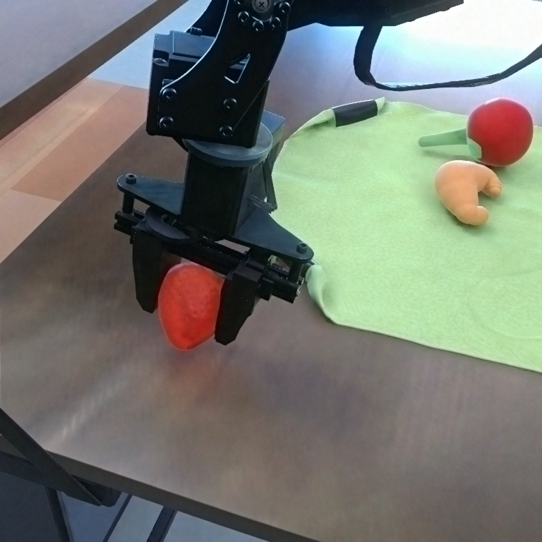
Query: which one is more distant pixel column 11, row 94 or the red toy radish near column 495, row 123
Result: Of the pair pixel column 11, row 94 and the red toy radish near column 495, row 123, the one farther out is the red toy radish near column 495, row 123.
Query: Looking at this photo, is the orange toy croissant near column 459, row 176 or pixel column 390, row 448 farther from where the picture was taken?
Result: Checking the orange toy croissant near column 459, row 176 against pixel column 390, row 448, the farther from the camera turns out to be the orange toy croissant near column 459, row 176.
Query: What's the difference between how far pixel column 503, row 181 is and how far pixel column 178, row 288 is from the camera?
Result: Pixel column 503, row 181 sits deeper in the scene than pixel column 178, row 288, by 18.8 centimeters.
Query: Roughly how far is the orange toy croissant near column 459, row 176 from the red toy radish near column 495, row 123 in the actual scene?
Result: As the crow flies, the orange toy croissant near column 459, row 176 to the red toy radish near column 495, row 123 is 6.3 centimeters.
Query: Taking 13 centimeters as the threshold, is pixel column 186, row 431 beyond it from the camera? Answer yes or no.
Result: Yes.
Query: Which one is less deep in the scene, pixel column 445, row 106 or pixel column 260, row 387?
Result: From the camera's viewpoint, the closer of pixel column 445, row 106 and pixel column 260, row 387 is pixel column 260, row 387.
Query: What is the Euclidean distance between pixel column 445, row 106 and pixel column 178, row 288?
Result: Taking depth into account, pixel column 445, row 106 and pixel column 178, row 288 are 38.8 centimeters apart.
